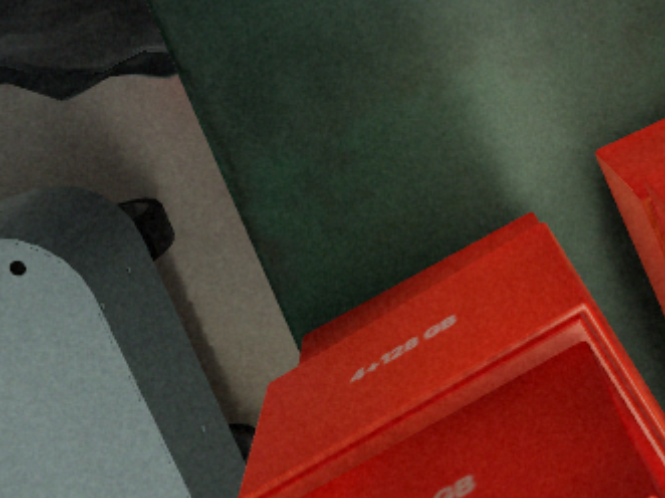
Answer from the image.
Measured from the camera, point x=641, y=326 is 12 in away.
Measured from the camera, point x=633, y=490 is 5 in away.
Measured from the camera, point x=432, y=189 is 11 in away.
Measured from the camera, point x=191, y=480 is 31 in away.
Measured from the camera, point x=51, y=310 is 28 in away.
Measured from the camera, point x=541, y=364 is 7 in away.
